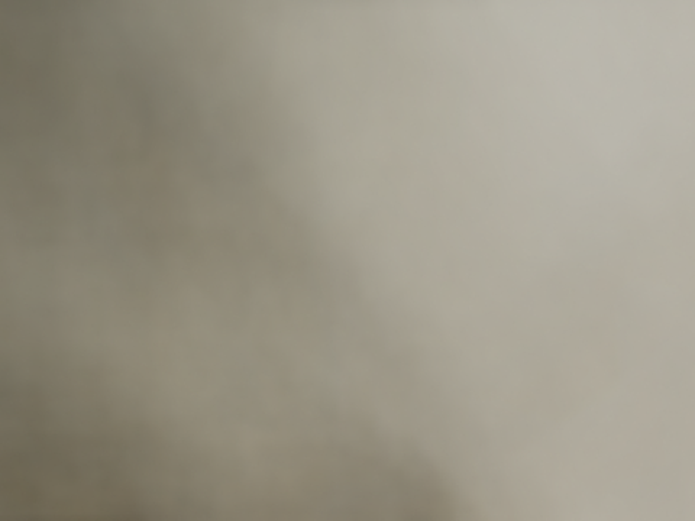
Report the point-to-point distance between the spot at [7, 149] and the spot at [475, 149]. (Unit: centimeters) 4.5
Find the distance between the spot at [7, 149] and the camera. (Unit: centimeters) 8.2
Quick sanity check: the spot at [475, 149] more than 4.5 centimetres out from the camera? Yes
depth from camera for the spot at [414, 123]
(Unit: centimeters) 8.8
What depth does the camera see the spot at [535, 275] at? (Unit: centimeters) 9.4
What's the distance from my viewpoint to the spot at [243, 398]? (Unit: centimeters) 9.3
